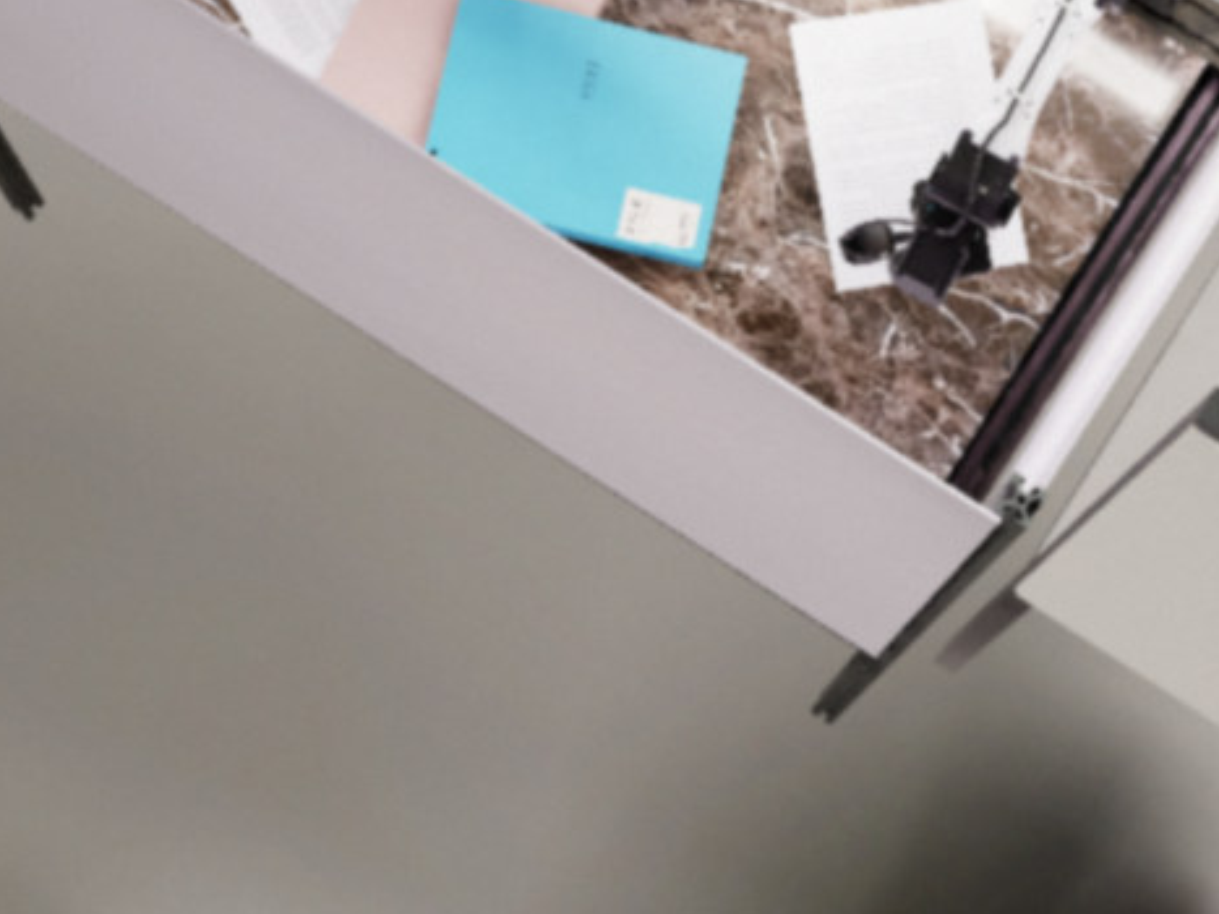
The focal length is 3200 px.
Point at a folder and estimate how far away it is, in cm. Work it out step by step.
Position in the image: (630, 124)
Edges: (438, 92), (725, 163)
Size in the image = sqrt((725 - 438)**2 + (163 - 92)**2) = 296 px
Physical size ~ 30.9 cm
Distance from the camera = focal length * physical size / size in the image = 3200 * 30.9 / 296 = 334.1 cm
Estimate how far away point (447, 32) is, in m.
3.383
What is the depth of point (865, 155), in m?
3.423
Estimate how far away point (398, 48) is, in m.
3.377
